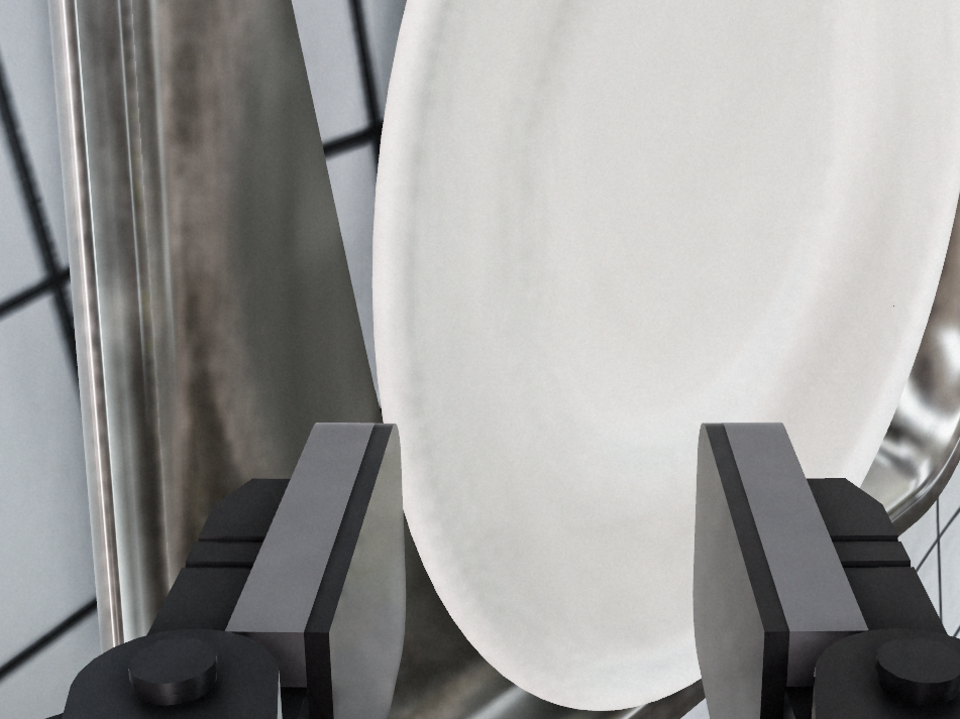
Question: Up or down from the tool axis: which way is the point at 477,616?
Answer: Down.

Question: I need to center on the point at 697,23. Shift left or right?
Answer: Right.

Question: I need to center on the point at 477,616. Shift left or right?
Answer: Left.

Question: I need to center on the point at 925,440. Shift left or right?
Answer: Right.

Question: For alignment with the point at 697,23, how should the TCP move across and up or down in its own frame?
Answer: Right 0.9 inches, up 1.0 inches.

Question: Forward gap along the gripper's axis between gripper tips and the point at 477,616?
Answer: 2.7 inches.

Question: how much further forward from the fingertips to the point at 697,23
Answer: 5.3 inches.

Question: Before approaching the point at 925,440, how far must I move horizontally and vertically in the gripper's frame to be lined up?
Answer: Right 3.4 inches, down 3.2 inches.

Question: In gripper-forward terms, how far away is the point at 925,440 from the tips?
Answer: 8.3 inches.

